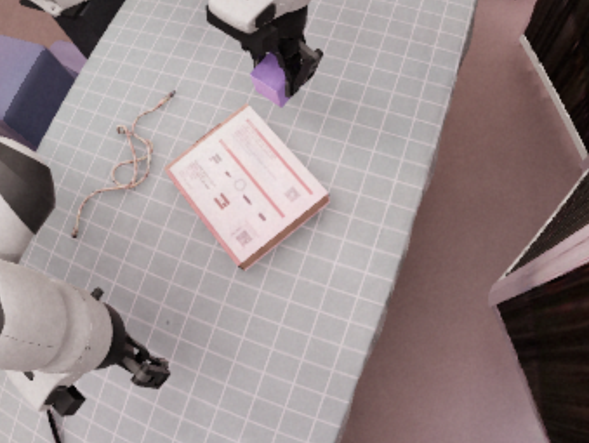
Looking through the camera, the purple block near (271, 79) is about 67.1 cm away.
Between the purple block near (271, 79) and pixel (2, 282), the distance is 46.4 cm.
Of pixel (214, 285) and pixel (18, 197), the one nearer the lens is pixel (18, 197).
Pixel (18, 197) and pixel (39, 318) are 10.7 cm apart.
The depth of pixel (2, 282) is 31.7 cm.
Between pixel (369, 112) and pixel (127, 428), the distance is 65.4 cm.
The real-world distance between pixel (188, 231) and pixel (214, 285) is approximately 10.0 cm.
